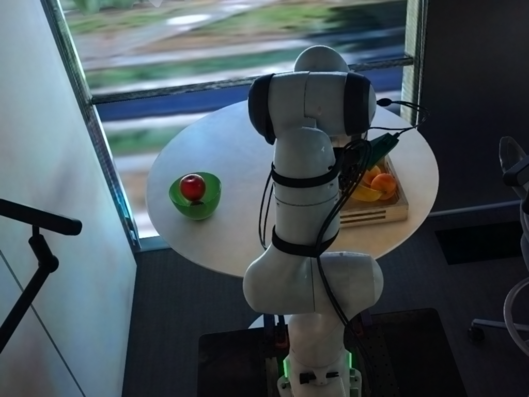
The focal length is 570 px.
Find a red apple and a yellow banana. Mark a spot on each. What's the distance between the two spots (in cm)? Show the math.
Red apple: at (194, 188), depth: about 164.2 cm
Yellow banana: at (367, 192), depth: about 155.4 cm
Gap across the image: about 48.3 cm
Depth gap = 164.2 - 155.4 = 8.8 cm
Straight-line distance = sqrt(gap across the image^2 + depth gap^2) = sqrt(48.3^2 + 8.8^2) = 49.1 cm
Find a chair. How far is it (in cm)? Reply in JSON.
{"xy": [473, 336], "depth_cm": 244.0}
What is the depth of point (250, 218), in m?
1.65
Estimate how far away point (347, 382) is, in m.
1.17
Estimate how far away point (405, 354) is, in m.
1.34
